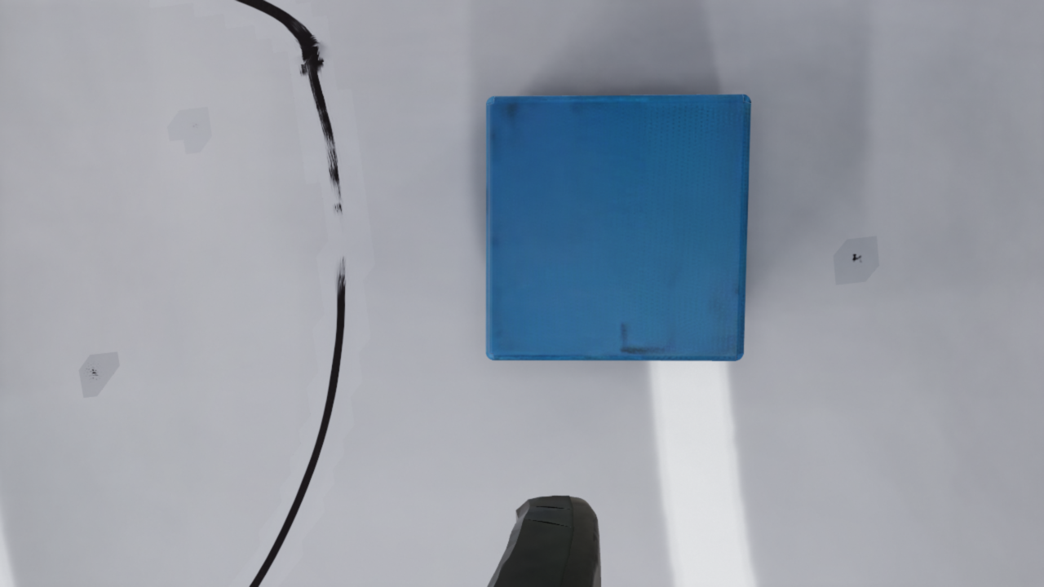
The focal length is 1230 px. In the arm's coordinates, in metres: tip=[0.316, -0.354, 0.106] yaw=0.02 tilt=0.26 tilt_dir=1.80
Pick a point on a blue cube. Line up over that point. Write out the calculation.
Blue cube: pixel (617, 197)
Going straight down, the gripper lands at: (767, 325)
Offset right in the image ≈ -0.034 m
Offset up in the image ≈ 0.033 m
Image right, in the arm's axes = (cos(yaw), sin(yaw)) = (cos(0.02), sin(0.02)) = (1.000, 0.020)
Image up, in the arm's axes = (-sin(yaw), cos(yaw)) = (-0.020, 1.000)
Move = offset right × image right + offset up × image up = -0.034 × (1.000, 0.020) + 0.033 × (-0.020, 1.000) = (-0.035, 0.032) m
New position = tip + move = (0.316, -0.354) + (-0.035, 0.032) = (0.281, -0.322) m
Length of the move = √((-0.035)² + 0.032²) = 0.047 m
Lined up to begin with (within 0.02 m)? 0.047 ≥ 0.02, so no
